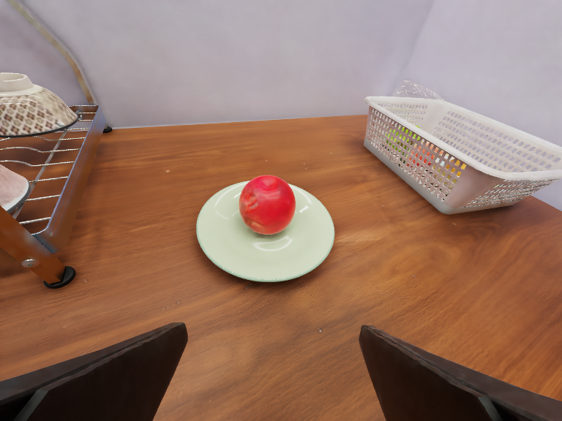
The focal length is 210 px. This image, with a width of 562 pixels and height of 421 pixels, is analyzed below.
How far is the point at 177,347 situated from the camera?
96mm

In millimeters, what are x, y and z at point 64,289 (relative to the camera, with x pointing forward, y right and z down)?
(216, -224, 81)

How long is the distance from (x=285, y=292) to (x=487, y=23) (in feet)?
2.634

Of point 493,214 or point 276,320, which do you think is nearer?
point 276,320

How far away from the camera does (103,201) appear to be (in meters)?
0.311

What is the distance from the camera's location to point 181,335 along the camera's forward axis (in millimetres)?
99

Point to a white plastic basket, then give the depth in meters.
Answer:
(483, 176), 0.299 meters

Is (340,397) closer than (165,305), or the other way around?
(340,397)

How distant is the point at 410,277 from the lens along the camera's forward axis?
0.891ft

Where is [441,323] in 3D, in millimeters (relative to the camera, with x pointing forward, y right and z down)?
(232, 178, 126)

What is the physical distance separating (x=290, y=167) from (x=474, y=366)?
37.8cm

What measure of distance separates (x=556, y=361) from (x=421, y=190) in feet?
0.895

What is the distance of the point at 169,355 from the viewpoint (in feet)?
0.294

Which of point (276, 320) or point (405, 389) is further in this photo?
point (276, 320)

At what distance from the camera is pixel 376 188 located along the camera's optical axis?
1.360 ft

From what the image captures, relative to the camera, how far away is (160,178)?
36.5 centimetres

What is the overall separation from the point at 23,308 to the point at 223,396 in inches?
8.25

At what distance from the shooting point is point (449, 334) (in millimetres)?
224

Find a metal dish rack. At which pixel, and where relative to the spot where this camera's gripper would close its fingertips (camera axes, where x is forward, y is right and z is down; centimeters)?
(34,249), offset (8.7, -21.7, -1.8)

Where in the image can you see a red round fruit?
[270, 205]
